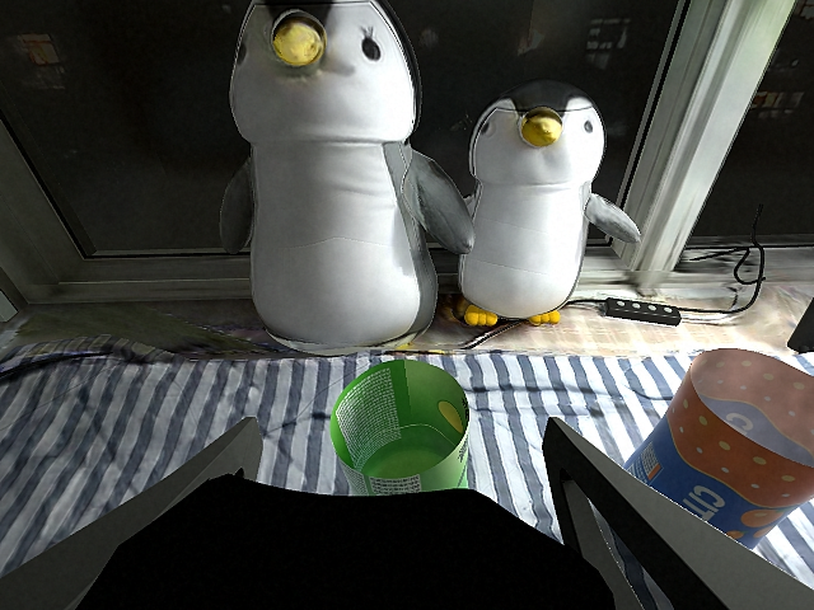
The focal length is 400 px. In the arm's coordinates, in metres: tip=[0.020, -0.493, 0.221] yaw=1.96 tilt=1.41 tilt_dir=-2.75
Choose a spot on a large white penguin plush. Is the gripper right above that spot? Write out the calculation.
Large white penguin plush: at (370, 281)
Going straight down, the gripper lands at: (411, 593)
Gap right in the image ~ -0.031 m
Gap up in the image ~ 0.205 m
Image right, in the arm's axes = (cos(yaw), sin(yaw)) = (cos(1.96), sin(1.96)) = (-0.379, 0.925)
Image up, in the arm's axes = (-sin(yaw), cos(yaw)) = (-0.925, -0.379)
Move = gap right * image right + gap up * image up = -0.031 * (-0.379, 0.925) + 0.205 * (-0.925, -0.379) = (-0.178, -0.106) m
Target = tip + move = (0.020, -0.493) + (-0.178, -0.106) = (-0.158, -0.599) m
Distance to move = sqrt((-0.178)**2 + (-0.106)**2) = 0.207 m
Lined up (within 0.02 m)? 0.207 >= 0.02, so no
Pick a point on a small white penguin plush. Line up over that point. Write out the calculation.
Small white penguin plush: at (515, 209)
Going straight down, the gripper lands at: (411, 593)
Gap right in the image ~ 0.094 m
Gap up in the image ~ 0.247 m
Image right, in the arm's axes = (cos(yaw), sin(yaw)) = (cos(1.96), sin(1.96)) = (-0.379, 0.925)
Image up, in the arm's axes = (-sin(yaw), cos(yaw)) = (-0.925, -0.379)
Move = gap right * image right + gap up * image up = 0.094 * (-0.379, 0.925) + 0.247 * (-0.925, -0.379) = (-0.264, -0.007) m
Target = tip + move = (0.020, -0.493) + (-0.264, -0.007) = (-0.244, -0.500) m
Distance to move = sqrt((-0.264)**2 + (-0.007)**2) = 0.264 m
Lined up before the move (within 0.02 m)? 0.264 >= 0.02, so no
